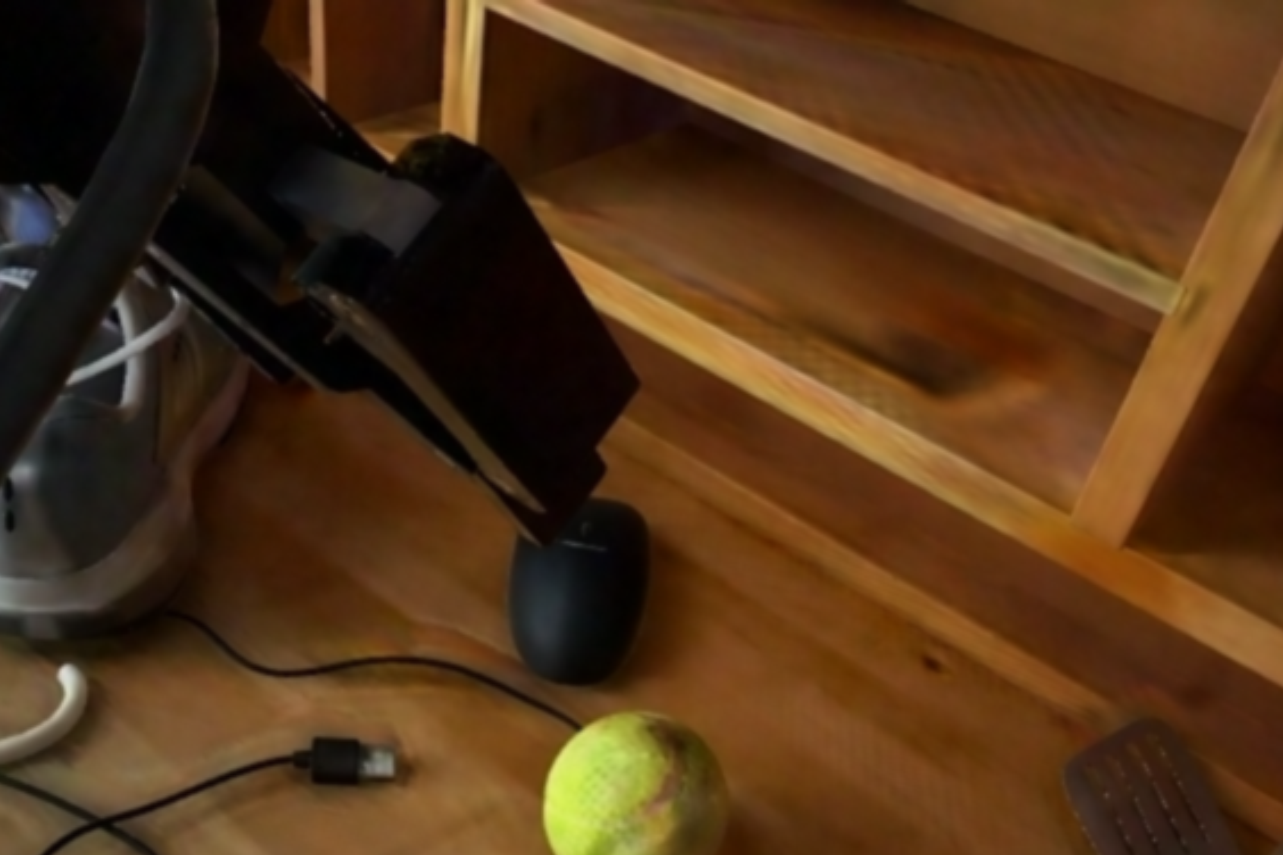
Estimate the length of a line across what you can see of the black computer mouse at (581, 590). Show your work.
Actual size: about 5.9 cm
Edges: (507, 584), (648, 597)
Size in pixels = sqrt((648 - 507)^2 + (597 - 584)^2) = 142 px
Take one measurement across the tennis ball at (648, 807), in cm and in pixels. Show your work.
Actual size: about 6.1 cm
Edges: (543, 807), (727, 807)
Size in pixels = 727 - 543 = 184 px
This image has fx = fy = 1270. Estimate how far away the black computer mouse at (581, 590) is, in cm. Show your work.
Distance from the camera = focal length * actual size / size in pixels = 1270 * 5.9 / 142 = 52.8 cm
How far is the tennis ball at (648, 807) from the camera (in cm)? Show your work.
Distance from the camera = focal length * actual size / size in pixels = 1270 * 6.1 / 184 = 42.1 cm
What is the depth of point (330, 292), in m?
0.162
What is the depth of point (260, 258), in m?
0.192
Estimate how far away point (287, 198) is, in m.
0.172
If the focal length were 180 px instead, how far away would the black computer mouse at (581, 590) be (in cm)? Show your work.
Distance from the camera = focal length * actual size / size in pixels = 180 * 5.9 / 142 = 7.5 cm
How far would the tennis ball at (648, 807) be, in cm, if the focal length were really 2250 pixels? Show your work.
Distance from the camera = focal length * actual size / size in pixels = 2250 * 6.1 / 184 = 74.6 cm
